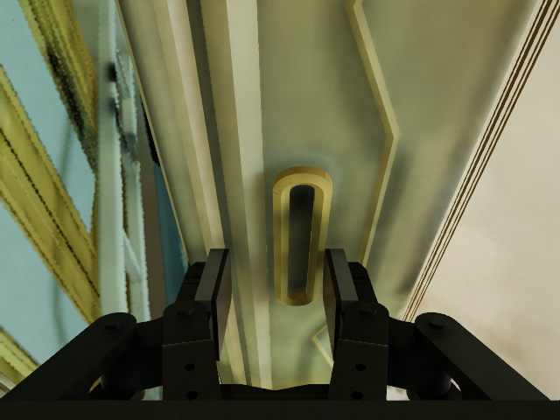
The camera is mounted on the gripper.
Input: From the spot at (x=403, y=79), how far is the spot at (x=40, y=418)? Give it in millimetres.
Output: 122 mm
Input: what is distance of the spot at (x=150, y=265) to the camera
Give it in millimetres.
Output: 176 mm
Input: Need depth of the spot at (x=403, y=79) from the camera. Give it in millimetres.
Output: 128 mm
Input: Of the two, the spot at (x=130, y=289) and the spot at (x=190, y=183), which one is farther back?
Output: the spot at (x=130, y=289)
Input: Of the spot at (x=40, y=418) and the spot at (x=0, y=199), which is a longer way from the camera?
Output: the spot at (x=0, y=199)
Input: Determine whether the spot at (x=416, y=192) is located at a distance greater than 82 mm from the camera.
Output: yes
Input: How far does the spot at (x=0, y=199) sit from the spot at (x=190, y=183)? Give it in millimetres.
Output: 56 mm
